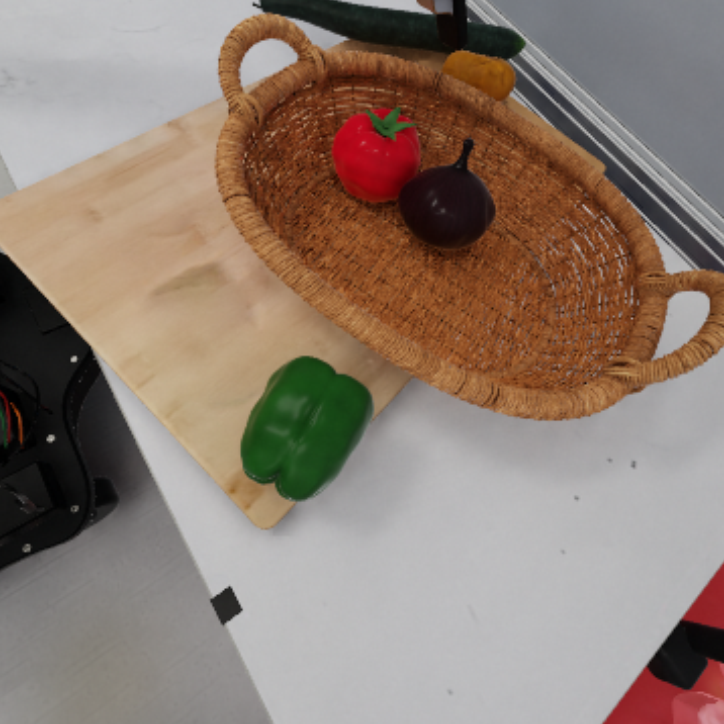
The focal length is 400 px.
Between the surface at 59,205 and the brown wicker basket @ 272,235, the distance is 0.221 meters.
In camera coordinates, the red tomato @ 360,146 has a depth of 0.332 meters.
The camera's distance to the dark green cucumber @ 316,13 comes out to 0.463 meters.
